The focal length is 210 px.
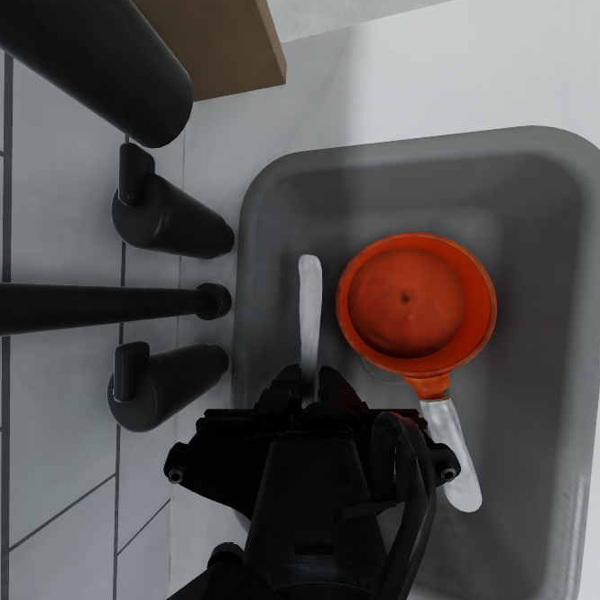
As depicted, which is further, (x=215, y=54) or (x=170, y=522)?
(x=170, y=522)

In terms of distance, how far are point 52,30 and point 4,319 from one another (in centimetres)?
7.0

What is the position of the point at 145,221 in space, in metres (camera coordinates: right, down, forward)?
(-0.061, -0.032, 0.086)

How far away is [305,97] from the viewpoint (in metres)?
0.119

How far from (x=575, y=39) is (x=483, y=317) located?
0.422 feet

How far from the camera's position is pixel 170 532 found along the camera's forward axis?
15.6 centimetres

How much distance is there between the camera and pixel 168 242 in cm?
9.2

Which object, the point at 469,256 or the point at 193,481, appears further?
the point at 469,256

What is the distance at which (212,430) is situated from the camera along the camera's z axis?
89 mm

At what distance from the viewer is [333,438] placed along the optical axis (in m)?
0.069

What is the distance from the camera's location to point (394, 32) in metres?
0.104

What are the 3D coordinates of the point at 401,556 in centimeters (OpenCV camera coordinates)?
(1.2, 2.8, 2.2)

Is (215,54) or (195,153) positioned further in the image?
(195,153)

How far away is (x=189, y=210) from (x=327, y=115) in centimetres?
9.4

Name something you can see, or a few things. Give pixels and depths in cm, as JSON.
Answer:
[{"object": "orange toy pan", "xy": [385, 308], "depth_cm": 14.8}, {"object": "grey spoon", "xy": [309, 325], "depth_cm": 12.5}, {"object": "tap knob", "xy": [158, 228], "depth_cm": 8.6}]

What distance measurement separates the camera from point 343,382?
113mm

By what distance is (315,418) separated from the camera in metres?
0.078

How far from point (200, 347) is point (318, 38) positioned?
18.8cm
